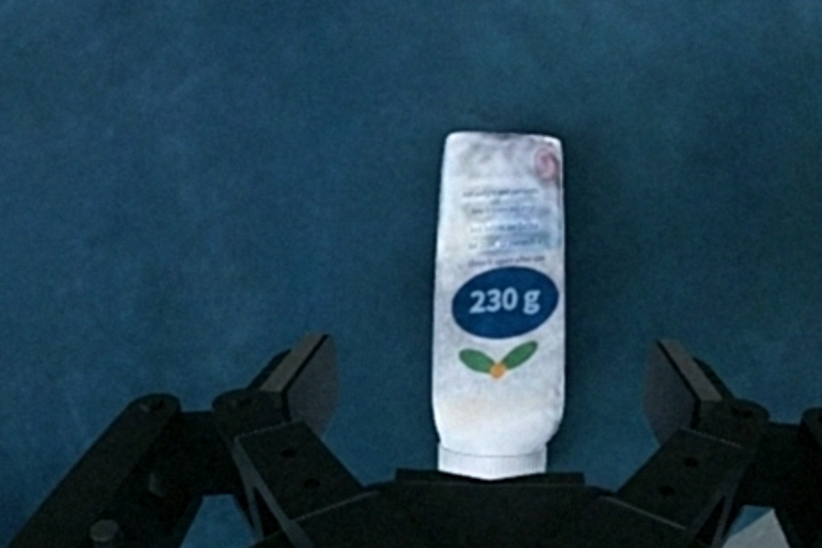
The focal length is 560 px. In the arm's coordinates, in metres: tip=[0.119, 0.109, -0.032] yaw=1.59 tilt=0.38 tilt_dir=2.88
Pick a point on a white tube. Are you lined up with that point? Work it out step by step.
White tube: pixel (500, 379)
Going straight down, the gripper lands at: (480, 356)
Error right in the picture ≈ 0.007 m
Error up in the picture ≈ -0.008 m
Picture right, in the arm's axes = (cos(yaw), sin(yaw)) = (cos(1.59), sin(1.59)) = (-0.019, 1.000)
Picture up, in the arm's axes = (-sin(yaw), cos(yaw)) = (-1.000, -0.019)
Move = error right × picture right + error up × picture up = 0.007 × (-0.019, 1.000) + (-0.008) × (-1.000, -0.019) = (0.008, 0.007) m
Target = tip + move = (0.119, 0.109) + (0.008, 0.007) = (0.127, 0.116) m
Distance to move = √(0.008² + 0.007²) = 0.011 m
Lined up (within 0.02 m)? 0.011 < 0.02, so yes
